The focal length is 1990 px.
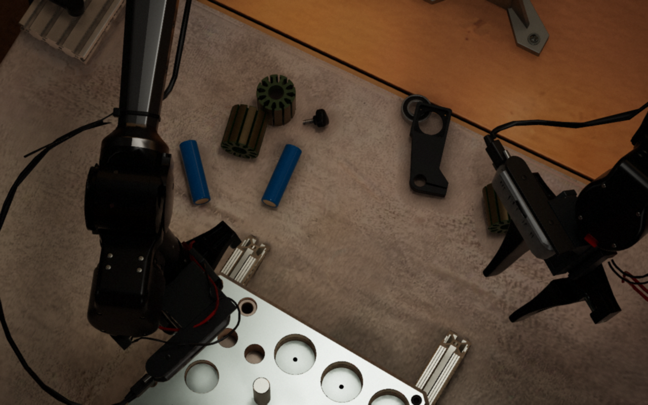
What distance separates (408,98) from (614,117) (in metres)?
0.409

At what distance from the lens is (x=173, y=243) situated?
5.675ft

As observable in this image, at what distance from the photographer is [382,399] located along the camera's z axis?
1909mm

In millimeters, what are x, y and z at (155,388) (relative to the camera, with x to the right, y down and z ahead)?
(-160, 176, 1891)

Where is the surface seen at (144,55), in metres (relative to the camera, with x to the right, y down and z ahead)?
(-0.150, -0.122, 1.664)

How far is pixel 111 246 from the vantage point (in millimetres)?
1666

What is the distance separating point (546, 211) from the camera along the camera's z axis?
166.3 centimetres

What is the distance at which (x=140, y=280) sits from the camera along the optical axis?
5.421 feet

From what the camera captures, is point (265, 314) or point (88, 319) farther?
point (265, 314)

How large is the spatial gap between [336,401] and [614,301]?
30.7 cm

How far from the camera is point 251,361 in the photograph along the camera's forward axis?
192.1cm

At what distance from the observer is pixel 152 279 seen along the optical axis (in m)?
1.679

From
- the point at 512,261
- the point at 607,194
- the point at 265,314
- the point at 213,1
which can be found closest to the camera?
the point at 607,194

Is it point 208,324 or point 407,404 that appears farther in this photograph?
point 407,404

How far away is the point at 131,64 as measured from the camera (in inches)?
65.47

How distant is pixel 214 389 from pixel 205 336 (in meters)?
0.182

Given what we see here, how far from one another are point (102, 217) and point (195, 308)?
14.0cm
